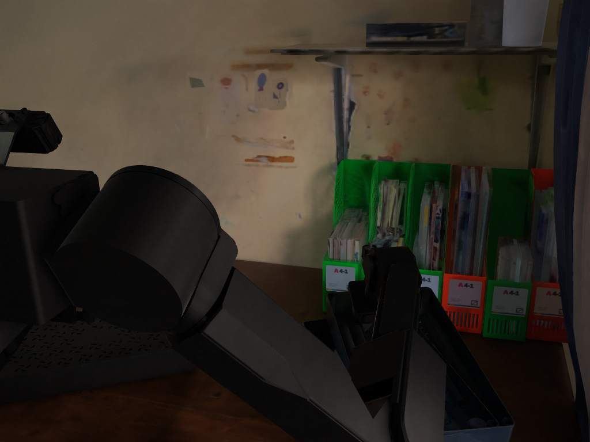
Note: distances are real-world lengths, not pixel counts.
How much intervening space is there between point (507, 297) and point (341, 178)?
0.539 meters

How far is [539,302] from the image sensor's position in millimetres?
1330

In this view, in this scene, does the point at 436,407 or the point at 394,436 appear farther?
the point at 436,407

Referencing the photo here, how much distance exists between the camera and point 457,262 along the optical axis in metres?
1.370

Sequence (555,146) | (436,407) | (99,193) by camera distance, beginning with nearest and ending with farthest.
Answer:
(99,193), (436,407), (555,146)

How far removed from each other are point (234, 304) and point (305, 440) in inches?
7.20

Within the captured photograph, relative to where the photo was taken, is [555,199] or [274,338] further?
[555,199]

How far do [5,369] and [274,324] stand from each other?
0.855m

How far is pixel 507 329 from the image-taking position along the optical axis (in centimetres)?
135.6

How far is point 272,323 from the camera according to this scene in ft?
1.882

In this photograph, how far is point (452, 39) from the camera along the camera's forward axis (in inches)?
49.36

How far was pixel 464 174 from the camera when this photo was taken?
1.449 meters

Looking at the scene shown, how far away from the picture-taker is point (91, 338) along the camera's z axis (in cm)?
129.5

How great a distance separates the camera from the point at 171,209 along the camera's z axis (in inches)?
20.13

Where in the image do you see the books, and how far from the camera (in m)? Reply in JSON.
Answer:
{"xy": [380, 227], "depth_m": 1.555}

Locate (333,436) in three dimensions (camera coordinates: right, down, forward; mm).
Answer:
(39, 221, 604)

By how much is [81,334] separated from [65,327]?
5.7 centimetres

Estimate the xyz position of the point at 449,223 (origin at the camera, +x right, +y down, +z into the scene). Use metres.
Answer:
(0.417, 0.005, 1.590)
